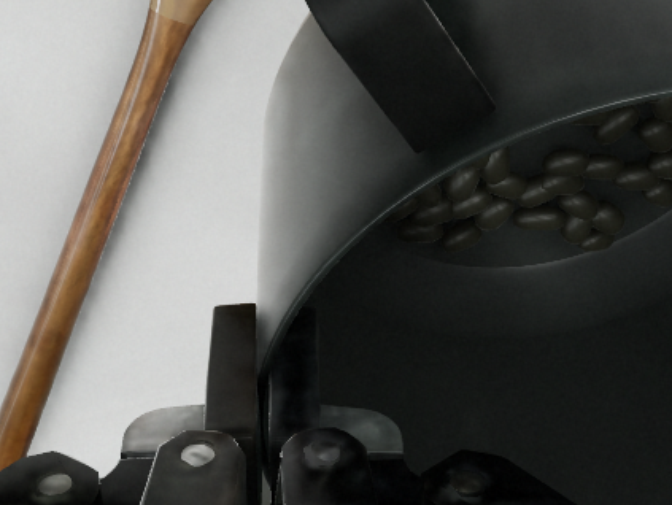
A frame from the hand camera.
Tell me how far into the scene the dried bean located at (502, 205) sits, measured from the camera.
Depth: 256 millimetres.

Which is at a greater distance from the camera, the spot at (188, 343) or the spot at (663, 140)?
The spot at (188, 343) is deeper.

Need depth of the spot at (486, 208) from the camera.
Maybe 258 millimetres.

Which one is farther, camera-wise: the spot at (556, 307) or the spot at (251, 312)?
It would be the spot at (556, 307).

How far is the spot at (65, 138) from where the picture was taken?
The depth is 324 millimetres.

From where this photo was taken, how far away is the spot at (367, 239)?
265 millimetres.

